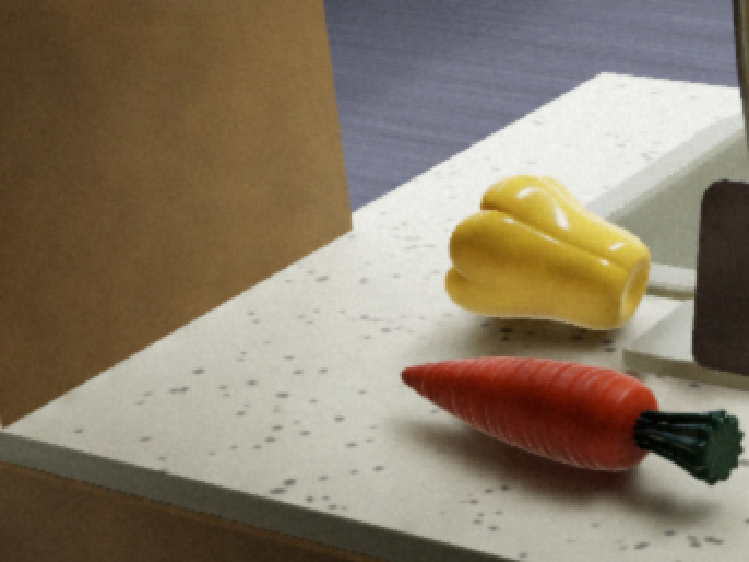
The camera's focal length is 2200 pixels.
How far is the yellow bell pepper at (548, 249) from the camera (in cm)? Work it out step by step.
Real size ~ 6.7 cm
Edges: (450, 237), (650, 262)
Size in the image = sqrt((650 - 450)**2 + (262 - 237)**2) = 202 px
Depth = focal length * real size / size in the image = 2200 * 6.7 / 202 = 73.0 cm
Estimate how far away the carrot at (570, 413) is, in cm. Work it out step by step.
Real size ~ 2.9 cm
Edges: (559, 461), (583, 365)
Size in the image = sqrt((583 - 559)**2 + (461 - 365)**2) = 99 px
Depth = focal length * real size / size in the image = 2200 * 2.9 / 99 = 64.4 cm
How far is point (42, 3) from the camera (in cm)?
68.8
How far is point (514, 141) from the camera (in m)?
0.926
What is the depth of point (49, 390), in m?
0.720
